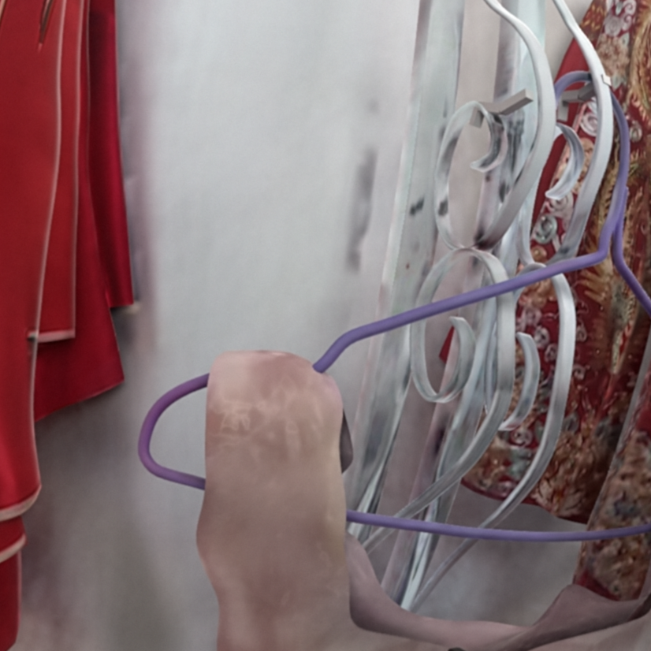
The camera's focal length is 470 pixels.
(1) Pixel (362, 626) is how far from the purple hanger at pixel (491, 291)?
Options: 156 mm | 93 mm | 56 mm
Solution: 156 mm
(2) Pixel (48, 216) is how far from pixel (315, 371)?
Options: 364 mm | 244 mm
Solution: 244 mm
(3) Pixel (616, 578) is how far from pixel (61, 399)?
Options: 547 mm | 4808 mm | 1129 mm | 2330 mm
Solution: 547 mm
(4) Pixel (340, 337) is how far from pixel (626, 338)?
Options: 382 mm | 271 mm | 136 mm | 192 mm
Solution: 382 mm
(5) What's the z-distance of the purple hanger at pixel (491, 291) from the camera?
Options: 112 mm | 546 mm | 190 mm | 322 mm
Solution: 190 mm
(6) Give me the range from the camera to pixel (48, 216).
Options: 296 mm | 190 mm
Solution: 296 mm
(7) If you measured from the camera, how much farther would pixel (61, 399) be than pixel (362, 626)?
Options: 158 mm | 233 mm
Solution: 233 mm
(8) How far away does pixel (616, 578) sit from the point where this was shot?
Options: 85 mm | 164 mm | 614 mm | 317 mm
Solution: 317 mm
